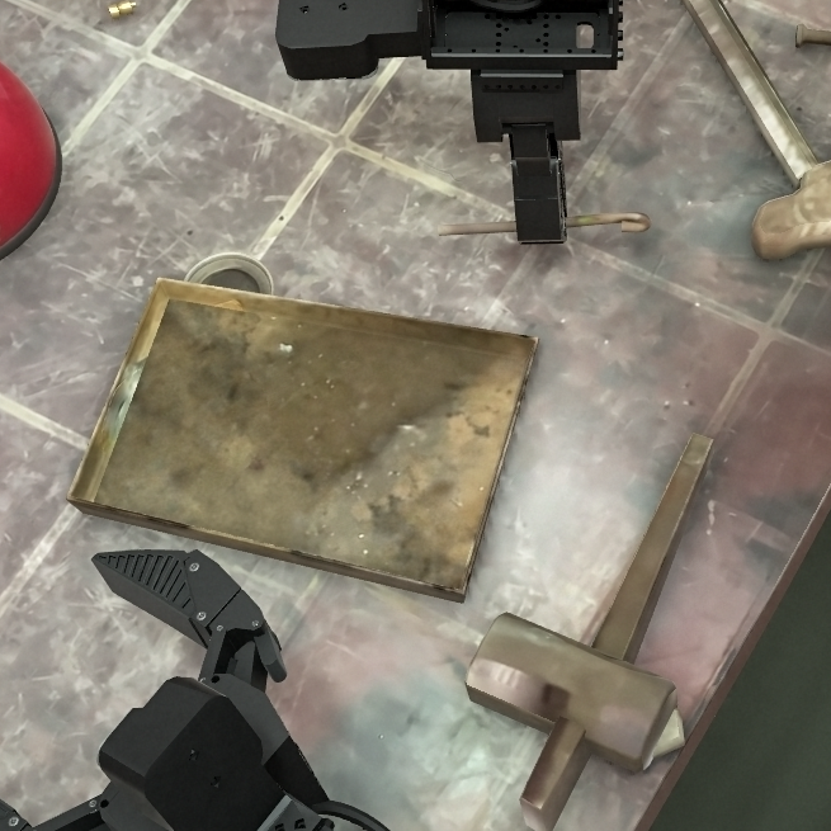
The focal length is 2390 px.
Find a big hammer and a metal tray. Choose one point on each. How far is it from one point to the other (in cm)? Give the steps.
Big hammer: at (506, 660), depth ≈ 128.2 cm
Metal tray: at (293, 477), depth ≈ 138.5 cm
Gap in the image plane ≈ 15.7 cm
Depth gap = 138.5 - 128.2 = 10.3 cm
Total distance = √(gap in the image plane² + depth gap²) = √(15.7² + 10.3²) = 18.8 cm
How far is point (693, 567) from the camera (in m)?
1.35
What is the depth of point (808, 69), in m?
1.53
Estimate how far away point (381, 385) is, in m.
1.42
